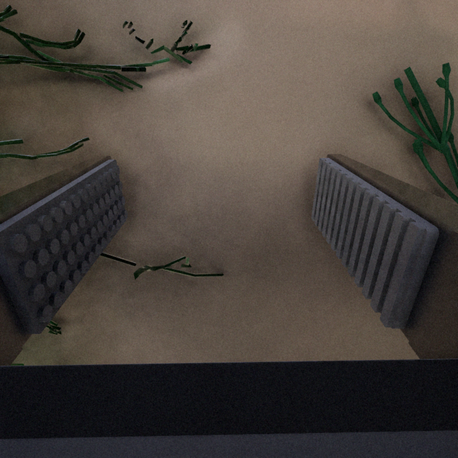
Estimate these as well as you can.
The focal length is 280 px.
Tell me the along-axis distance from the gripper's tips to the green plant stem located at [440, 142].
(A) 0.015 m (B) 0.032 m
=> A
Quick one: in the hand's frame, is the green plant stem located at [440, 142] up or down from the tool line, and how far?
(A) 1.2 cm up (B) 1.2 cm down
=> A
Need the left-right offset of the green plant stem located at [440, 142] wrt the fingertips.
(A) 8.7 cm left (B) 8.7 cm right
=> B
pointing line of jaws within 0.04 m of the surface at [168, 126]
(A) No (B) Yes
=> B
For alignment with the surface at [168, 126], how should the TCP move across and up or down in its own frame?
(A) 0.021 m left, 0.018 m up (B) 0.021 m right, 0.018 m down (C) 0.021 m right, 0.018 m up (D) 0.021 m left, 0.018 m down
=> A
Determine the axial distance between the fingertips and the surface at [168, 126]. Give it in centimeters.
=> 2.3 cm
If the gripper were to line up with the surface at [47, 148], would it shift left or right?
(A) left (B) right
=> A
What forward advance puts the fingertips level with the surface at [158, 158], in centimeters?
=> 1.6 cm
